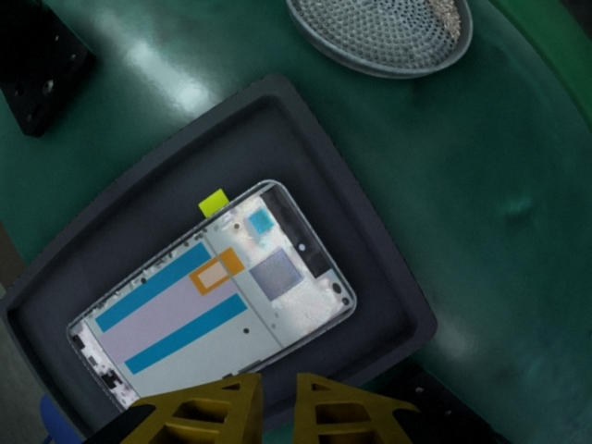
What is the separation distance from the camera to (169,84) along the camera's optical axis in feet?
0.465

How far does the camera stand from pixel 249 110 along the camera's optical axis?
133 mm

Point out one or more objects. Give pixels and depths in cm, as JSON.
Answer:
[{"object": "round metal screw tray", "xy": [418, 42], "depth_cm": 13.8}]

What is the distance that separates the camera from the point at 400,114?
5.71 inches

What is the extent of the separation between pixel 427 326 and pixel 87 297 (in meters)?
0.193

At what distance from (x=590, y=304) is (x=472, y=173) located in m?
0.182

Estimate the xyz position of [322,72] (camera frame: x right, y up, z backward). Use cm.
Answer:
(1.4, 8.1, -14.4)

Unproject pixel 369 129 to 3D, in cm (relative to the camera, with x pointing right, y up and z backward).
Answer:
(3.9, 4.9, -14.5)

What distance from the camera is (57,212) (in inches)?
5.59

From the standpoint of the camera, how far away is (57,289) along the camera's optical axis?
5.46 inches

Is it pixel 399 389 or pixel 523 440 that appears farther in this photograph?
pixel 523 440

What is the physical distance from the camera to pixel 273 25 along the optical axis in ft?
0.466

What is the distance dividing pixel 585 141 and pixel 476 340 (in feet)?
0.615

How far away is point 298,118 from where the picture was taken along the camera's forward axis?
0.129 metres

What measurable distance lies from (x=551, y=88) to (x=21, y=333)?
1.439ft

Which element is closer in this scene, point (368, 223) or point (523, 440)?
point (368, 223)

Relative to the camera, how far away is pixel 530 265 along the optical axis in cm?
14.9
